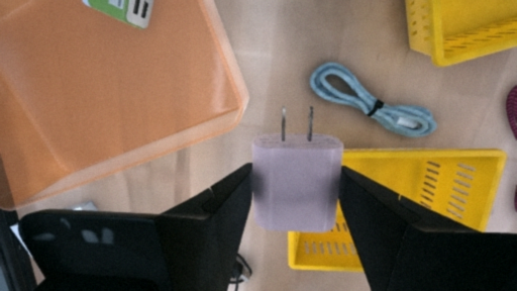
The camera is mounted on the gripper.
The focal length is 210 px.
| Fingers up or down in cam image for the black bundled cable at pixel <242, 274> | down |
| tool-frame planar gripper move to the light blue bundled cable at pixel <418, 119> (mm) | right by 113; up by 8 |
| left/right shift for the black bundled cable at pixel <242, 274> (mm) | left by 45 |
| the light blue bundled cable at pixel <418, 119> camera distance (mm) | 181 |
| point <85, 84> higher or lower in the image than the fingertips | higher |
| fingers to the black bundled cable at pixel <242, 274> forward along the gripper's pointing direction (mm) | 71 |
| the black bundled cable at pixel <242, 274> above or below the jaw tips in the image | below |
